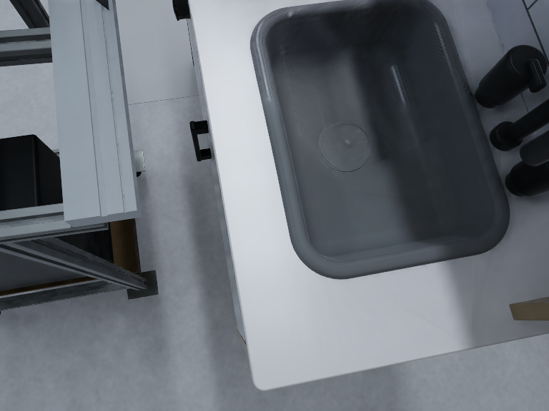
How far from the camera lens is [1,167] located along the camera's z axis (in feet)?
1.479

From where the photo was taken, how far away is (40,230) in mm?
289

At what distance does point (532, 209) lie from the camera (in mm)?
351

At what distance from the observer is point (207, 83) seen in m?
0.351

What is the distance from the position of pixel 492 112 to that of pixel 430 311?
0.595 ft

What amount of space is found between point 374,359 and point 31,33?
14.42 inches

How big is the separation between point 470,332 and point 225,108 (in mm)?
256

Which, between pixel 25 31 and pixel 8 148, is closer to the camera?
pixel 25 31

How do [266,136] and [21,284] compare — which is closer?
[266,136]

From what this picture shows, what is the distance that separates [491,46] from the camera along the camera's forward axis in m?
0.388

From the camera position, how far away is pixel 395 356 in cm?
30.9

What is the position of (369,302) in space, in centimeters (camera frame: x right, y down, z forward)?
(7.0, 7.2, 31.7)

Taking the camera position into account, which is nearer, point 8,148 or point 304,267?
point 304,267

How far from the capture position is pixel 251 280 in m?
0.312

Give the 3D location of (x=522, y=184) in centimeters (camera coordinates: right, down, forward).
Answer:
(18.9, -1.6, 33.2)

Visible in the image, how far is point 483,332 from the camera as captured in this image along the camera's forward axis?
321 mm

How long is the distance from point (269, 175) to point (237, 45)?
12.2 cm

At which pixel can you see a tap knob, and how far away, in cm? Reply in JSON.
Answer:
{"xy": [512, 70], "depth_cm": 32.2}
